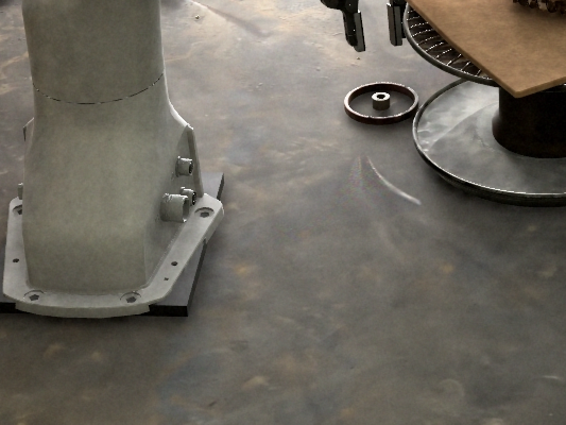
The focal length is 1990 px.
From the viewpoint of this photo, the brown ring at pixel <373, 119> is six feet away.
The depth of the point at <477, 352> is five feet.
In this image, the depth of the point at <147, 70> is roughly five feet.
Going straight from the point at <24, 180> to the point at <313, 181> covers one foot.
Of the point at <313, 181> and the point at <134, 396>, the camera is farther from the point at <313, 181>.
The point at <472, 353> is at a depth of five feet.
